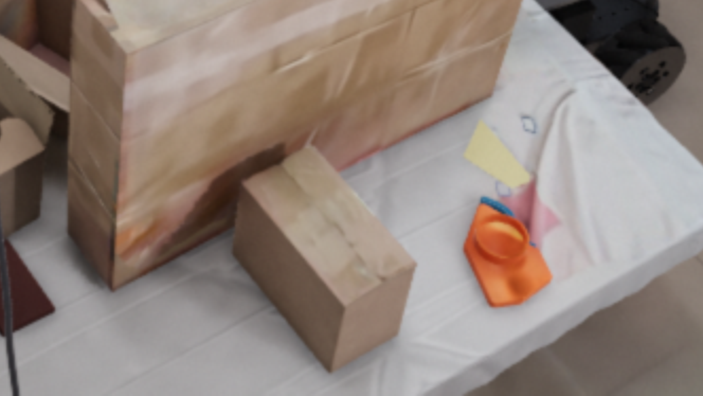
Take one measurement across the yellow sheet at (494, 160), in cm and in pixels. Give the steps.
Real size ≈ 9.8 cm
Endpoints: (472, 138), (519, 186)
Apparent size = √((519 - 472)² + (186 - 138)²) = 67 px
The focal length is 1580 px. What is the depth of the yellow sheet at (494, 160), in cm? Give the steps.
Distance from the camera = focal length × real size / apparent size = 1580 × 9.8 / 67 = 231.1 cm
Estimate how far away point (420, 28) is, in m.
2.003
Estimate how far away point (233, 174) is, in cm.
193.7
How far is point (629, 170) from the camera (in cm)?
222.5
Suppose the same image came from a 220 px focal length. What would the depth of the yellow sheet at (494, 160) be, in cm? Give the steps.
Distance from the camera = focal length × real size / apparent size = 220 × 9.8 / 67 = 32.2 cm
